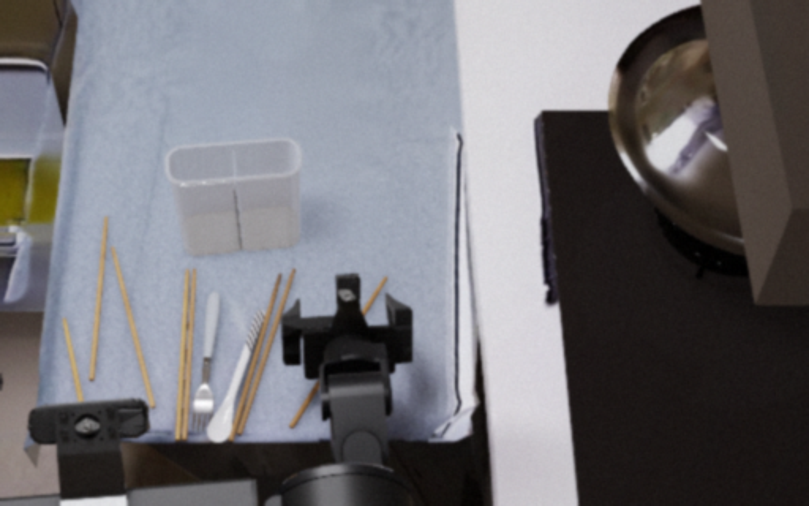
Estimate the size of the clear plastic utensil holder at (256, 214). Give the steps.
Physical span: about 15.0 cm
Edges: (174, 201), (300, 192)
Span in the image = sqrt((300 - 174)^2 + (201 - 192)^2) = 126 px
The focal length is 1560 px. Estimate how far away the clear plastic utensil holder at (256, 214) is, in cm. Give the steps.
Depth = focal length * physical span / span in the image = 1560 * 15.0 / 126 = 185.7 cm
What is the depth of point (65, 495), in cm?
124.6
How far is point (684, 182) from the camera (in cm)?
173.1
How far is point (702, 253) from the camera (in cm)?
185.4
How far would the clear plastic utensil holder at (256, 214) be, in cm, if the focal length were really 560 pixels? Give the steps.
Depth = focal length * physical span / span in the image = 560 * 15.0 / 126 = 66.7 cm
